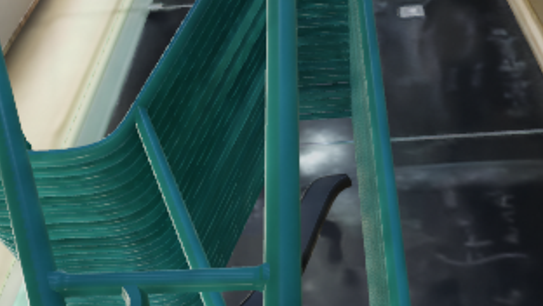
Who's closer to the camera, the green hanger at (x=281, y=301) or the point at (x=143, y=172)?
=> The green hanger at (x=281, y=301)
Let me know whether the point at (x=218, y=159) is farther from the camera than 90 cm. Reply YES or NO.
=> NO
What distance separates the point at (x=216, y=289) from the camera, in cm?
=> 17 cm
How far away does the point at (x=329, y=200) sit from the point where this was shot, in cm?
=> 76 cm
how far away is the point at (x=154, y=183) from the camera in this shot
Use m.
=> 0.40 m
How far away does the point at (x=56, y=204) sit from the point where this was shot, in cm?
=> 38 cm
